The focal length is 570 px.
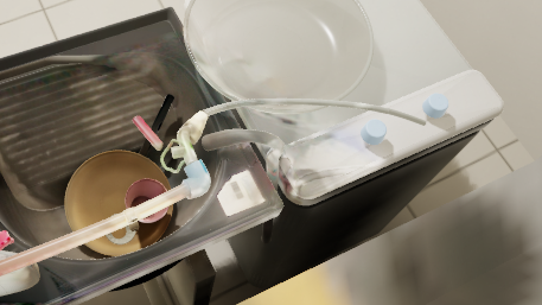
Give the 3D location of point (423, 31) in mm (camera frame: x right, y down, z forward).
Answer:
(366, -292, 1424)

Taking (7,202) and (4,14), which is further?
(4,14)

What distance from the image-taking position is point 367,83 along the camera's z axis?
1330 mm

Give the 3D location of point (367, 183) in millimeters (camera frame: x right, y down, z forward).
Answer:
(210, 69, 1291)

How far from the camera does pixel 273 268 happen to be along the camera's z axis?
1.673 meters

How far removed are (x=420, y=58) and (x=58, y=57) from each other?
830 millimetres

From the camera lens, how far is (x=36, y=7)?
2.301 meters

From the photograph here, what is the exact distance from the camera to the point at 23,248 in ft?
3.320

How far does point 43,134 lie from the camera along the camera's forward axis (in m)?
1.215

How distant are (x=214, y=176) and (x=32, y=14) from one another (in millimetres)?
1488

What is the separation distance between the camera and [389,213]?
69.82 inches

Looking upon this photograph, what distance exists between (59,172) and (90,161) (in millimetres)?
71

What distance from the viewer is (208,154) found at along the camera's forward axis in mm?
1279

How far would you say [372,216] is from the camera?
5.541ft

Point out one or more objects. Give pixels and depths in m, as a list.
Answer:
- hose [300,101]: 1.083 m
- wall pipe [101,230]: 0.780 m
- clear plastic bowl [310,38]: 1.361 m

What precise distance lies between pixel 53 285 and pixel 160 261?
0.195 metres
